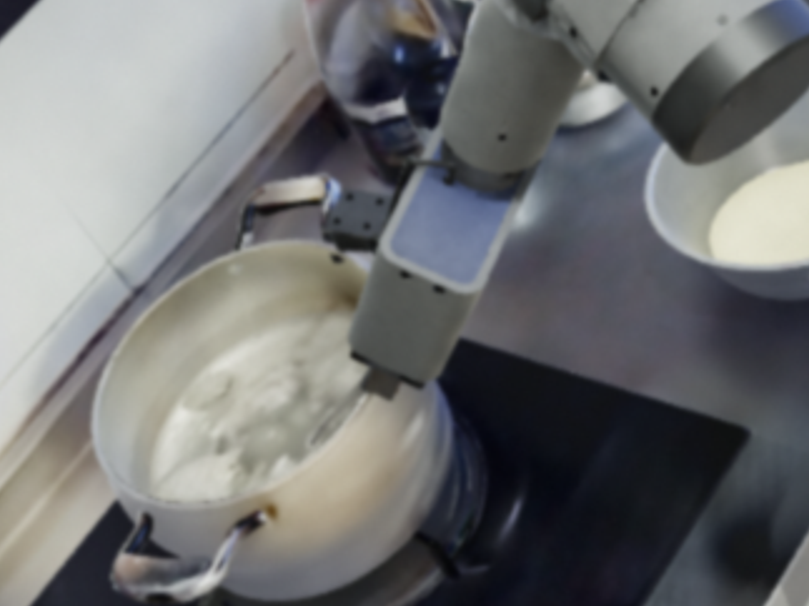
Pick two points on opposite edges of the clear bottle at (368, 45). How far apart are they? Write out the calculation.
Real size ≈ 10.0 cm
Endpoints: (321, 74), (432, 9)
Apparent size = sqrt((432 - 321)^2 + (74 - 9)^2) = 129 px
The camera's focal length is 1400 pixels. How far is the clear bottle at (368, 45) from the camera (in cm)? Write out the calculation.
Depth = focal length * real size / apparent size = 1400 * 10.0 / 129 = 108.5 cm
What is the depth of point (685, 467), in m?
0.862
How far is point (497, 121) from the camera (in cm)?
54.4
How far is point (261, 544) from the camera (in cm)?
80.9
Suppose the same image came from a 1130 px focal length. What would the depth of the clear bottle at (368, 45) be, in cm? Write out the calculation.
Depth = focal length * real size / apparent size = 1130 * 10.0 / 129 = 87.6 cm
